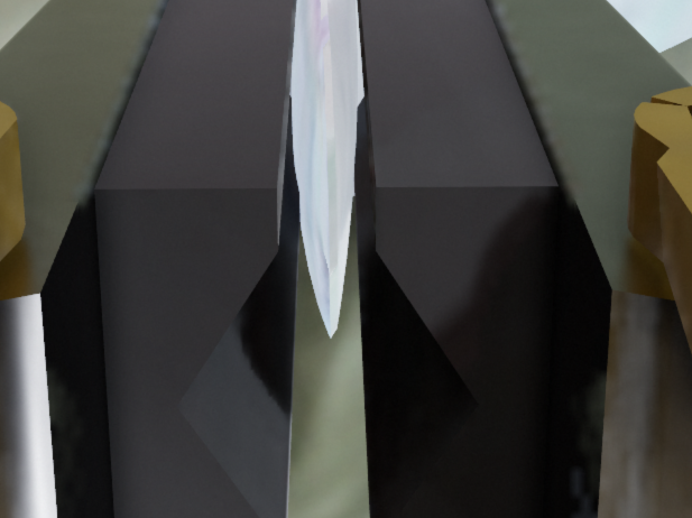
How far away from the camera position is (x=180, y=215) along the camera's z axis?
0.222ft

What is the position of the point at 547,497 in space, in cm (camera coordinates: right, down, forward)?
(0.9, 1.0, 7.1)

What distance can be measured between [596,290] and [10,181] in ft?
0.069

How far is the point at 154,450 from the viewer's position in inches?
2.82

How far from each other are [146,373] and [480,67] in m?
0.026

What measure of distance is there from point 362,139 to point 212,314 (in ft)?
0.191

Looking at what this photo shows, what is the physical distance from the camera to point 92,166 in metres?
0.068

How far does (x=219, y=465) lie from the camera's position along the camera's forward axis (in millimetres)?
72

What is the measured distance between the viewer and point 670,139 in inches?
2.16

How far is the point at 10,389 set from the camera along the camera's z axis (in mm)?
55

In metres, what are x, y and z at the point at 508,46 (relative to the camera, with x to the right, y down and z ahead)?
(0.009, -0.011, 0.086)

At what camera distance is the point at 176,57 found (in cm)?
8.7

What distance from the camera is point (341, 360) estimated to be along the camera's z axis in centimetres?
16.9

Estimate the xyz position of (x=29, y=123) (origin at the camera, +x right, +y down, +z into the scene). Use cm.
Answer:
(-1.4, -0.6, 7.3)

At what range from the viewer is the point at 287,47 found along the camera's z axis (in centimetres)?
8.8
